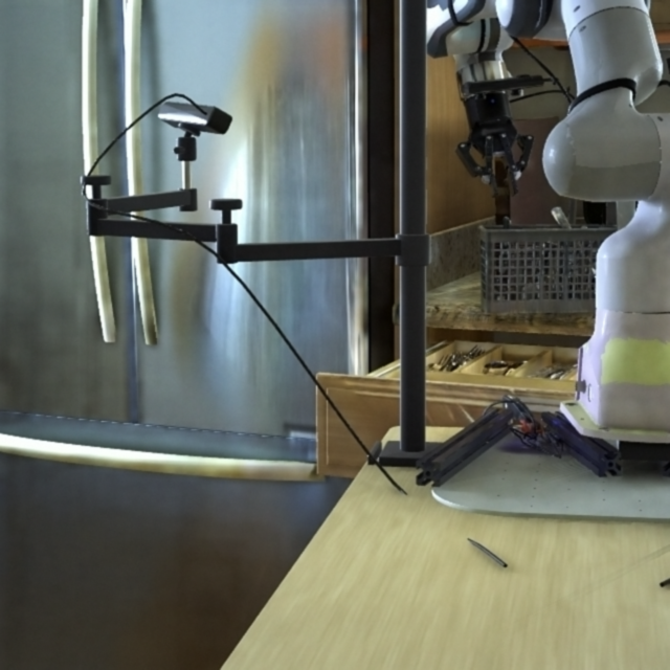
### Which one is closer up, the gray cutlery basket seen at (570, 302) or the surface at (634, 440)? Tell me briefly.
The surface at (634, 440) is closer to the camera.

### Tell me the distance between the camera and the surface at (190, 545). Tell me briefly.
Somewhere near 2.7 m.

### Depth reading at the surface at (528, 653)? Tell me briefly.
Maybe 1.2 m.

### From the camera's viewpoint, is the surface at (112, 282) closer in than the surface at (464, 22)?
No

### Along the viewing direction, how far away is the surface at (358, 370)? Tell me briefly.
About 2.5 m from the camera.

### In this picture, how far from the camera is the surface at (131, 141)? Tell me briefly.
Maybe 2.5 m.

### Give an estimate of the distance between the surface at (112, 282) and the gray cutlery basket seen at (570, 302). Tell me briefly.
About 0.8 m.

